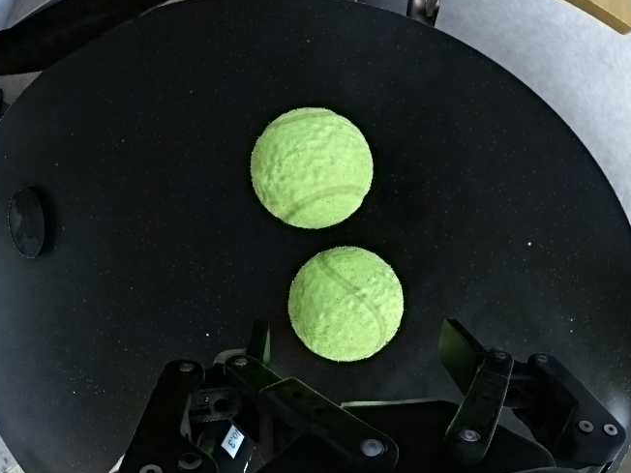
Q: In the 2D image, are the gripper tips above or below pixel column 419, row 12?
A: Below
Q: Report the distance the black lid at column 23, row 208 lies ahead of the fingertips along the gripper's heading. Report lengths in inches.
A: 4.5 in
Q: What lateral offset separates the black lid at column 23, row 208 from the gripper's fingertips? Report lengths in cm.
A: Left by 31.6 cm
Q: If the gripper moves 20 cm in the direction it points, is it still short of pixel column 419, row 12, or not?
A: No
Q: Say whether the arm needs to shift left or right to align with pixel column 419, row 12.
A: Right
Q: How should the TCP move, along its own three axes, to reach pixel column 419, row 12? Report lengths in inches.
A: Right by 3.3 in, up by 9.4 in and forward by 4.9 in
